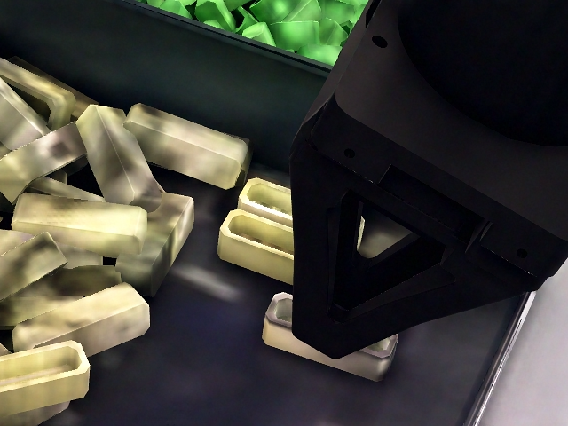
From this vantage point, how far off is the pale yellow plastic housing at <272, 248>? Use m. 0.603 metres.
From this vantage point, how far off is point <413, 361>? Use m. 0.594 metres.
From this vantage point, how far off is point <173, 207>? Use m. 0.608 metres.
